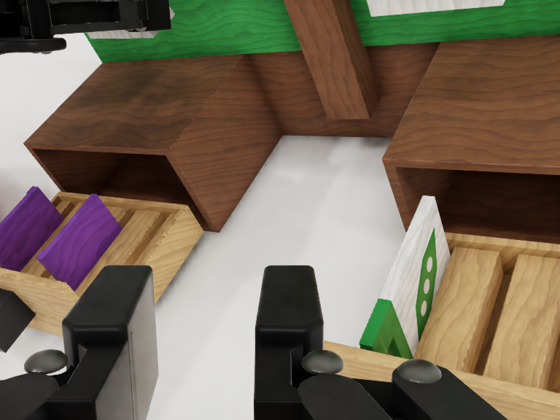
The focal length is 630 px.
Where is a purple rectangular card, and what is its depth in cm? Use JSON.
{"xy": [64, 256], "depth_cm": 33.2}
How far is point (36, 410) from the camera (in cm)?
6.0
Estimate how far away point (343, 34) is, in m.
0.310
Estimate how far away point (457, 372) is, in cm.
18.7
